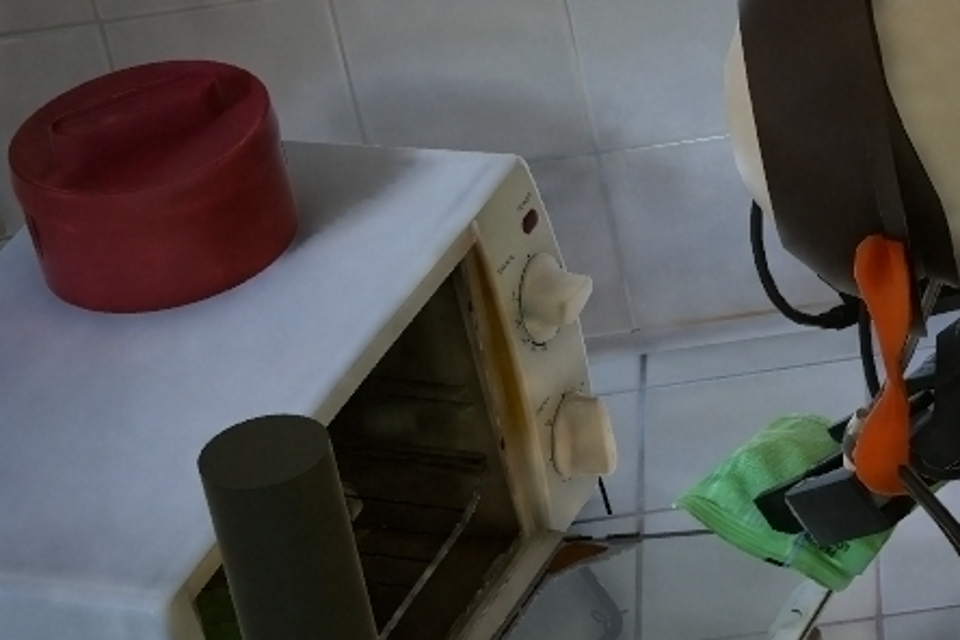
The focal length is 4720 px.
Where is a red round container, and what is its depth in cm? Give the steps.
Location: (184, 217)
Edge pixels: (28, 229), (282, 144)
Span in pixels = √((282 - 28)² + (229 - 144)²) = 268 px
Actual span ≈ 11.8 cm
Distance = focal length × actual span / span in pixels = 4720 × 11.8 / 268 = 207.8 cm
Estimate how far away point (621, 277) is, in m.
2.34
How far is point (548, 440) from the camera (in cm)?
216.1
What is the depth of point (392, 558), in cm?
218.3
